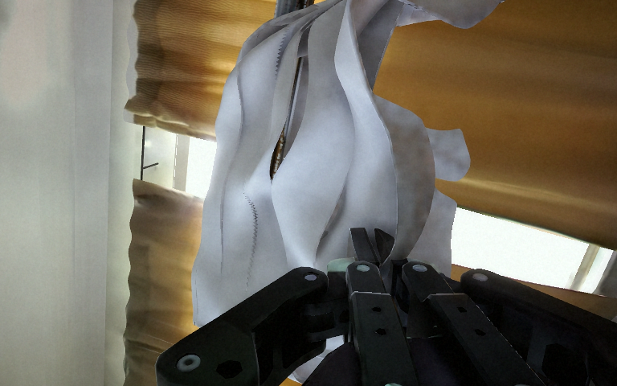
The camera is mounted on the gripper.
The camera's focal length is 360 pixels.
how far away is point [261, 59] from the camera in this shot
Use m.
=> From the lens, point [261, 59] is about 0.201 m away.
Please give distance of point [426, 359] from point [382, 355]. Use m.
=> The distance from point [426, 359] to point [382, 355] is 0.016 m.
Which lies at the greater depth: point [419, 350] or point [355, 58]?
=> Depth comparison of point [419, 350] and point [355, 58]: the farther is point [355, 58].
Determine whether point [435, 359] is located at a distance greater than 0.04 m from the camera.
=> Yes
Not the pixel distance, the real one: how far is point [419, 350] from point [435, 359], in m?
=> Point [419, 350] and point [435, 359] sit about 0.004 m from each other.
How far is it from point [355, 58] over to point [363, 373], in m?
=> Between point [355, 58] and point [363, 373], the distance is 0.098 m.
